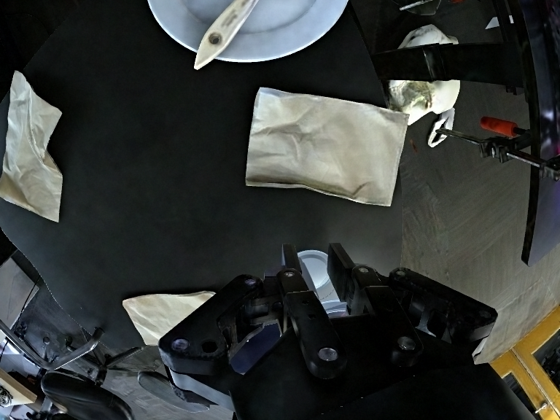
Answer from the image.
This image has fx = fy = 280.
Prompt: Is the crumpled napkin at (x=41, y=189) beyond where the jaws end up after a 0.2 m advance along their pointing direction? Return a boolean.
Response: false

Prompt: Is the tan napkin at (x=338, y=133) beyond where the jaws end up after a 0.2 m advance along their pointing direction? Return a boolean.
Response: false

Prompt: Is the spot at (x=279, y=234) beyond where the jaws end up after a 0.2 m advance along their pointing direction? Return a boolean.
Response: false

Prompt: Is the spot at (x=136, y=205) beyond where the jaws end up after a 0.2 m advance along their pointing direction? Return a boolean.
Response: false

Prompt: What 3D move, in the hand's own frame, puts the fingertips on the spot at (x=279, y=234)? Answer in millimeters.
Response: 11 to the left, 34 down and 128 forward

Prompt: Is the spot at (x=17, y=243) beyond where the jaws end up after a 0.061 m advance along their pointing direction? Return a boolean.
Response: true

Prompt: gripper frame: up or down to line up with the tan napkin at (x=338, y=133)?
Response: up

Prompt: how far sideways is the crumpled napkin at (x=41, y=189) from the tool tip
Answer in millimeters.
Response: 297 to the left

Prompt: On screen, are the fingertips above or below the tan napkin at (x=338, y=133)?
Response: below

